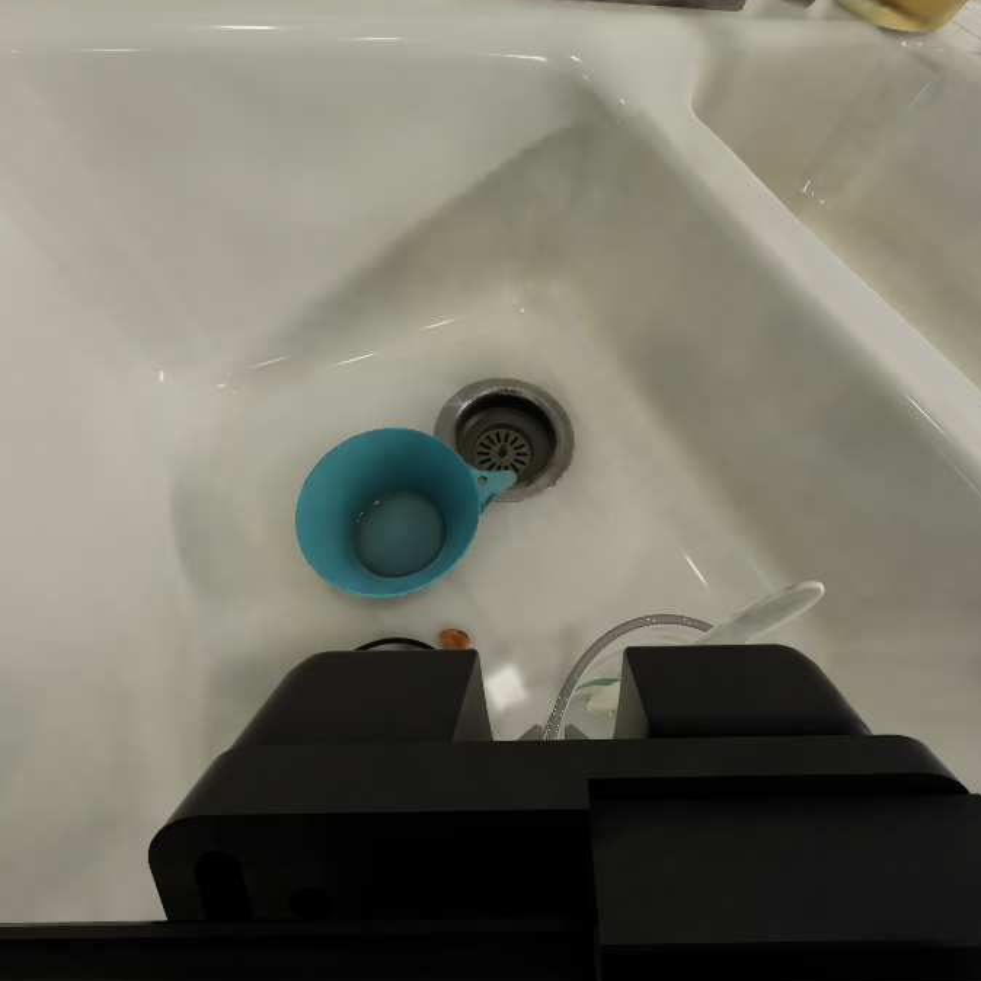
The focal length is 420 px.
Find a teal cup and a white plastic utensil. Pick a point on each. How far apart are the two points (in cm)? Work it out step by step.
Teal cup: at (364, 527), depth ≈ 27.9 cm
White plastic utensil: at (745, 628), depth ≈ 13.3 cm
Gap in the image plane ≈ 18.5 cm
Depth gap = 27.9 - 13.3 = 14.6 cm
Straight-line distance = √(gap in the image plane² + depth gap²) = √(18.5² + 14.6²) = 23.6 cm
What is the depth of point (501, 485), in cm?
25.5
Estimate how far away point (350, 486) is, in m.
0.26
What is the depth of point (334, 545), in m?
0.24
